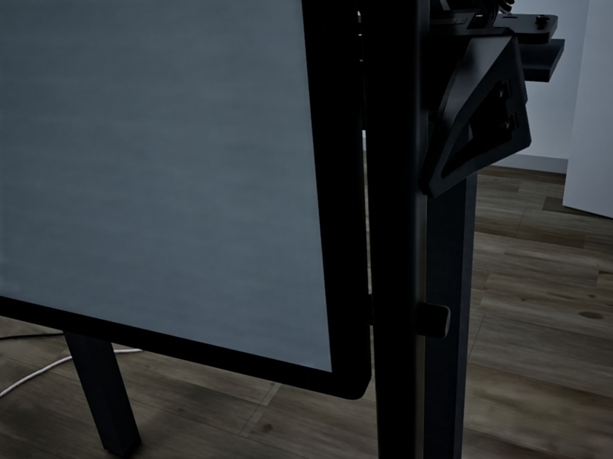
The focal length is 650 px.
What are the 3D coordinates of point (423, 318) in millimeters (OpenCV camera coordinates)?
(63, 48, 351)

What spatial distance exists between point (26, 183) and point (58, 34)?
0.369 ft

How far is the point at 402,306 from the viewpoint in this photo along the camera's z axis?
33.6cm

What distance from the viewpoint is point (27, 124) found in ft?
1.273

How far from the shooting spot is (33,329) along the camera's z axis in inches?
72.13

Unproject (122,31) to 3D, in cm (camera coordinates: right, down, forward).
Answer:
(-9.2, -9.9, 32.8)

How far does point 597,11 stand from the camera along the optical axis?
5.953 feet

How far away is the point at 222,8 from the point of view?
0.300 m

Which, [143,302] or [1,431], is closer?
[143,302]

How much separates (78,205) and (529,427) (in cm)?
124.2

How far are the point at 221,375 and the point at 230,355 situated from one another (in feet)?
4.031

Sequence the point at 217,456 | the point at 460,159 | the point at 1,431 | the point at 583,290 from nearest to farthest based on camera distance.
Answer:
the point at 460,159 < the point at 217,456 < the point at 1,431 < the point at 583,290

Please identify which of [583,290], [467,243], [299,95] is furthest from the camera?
[583,290]

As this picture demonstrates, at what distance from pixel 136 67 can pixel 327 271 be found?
0.146 metres

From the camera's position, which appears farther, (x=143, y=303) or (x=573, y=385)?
(x=573, y=385)

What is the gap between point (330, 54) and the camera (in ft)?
0.950

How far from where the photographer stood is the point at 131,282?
0.427 metres

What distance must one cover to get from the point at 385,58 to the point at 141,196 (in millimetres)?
178

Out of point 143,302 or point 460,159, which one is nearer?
point 460,159

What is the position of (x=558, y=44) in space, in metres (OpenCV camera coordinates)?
(0.257, -0.188, 0.666)

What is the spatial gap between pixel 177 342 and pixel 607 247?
1.789m

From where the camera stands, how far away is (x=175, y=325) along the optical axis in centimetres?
43.2

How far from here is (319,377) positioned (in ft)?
1.319
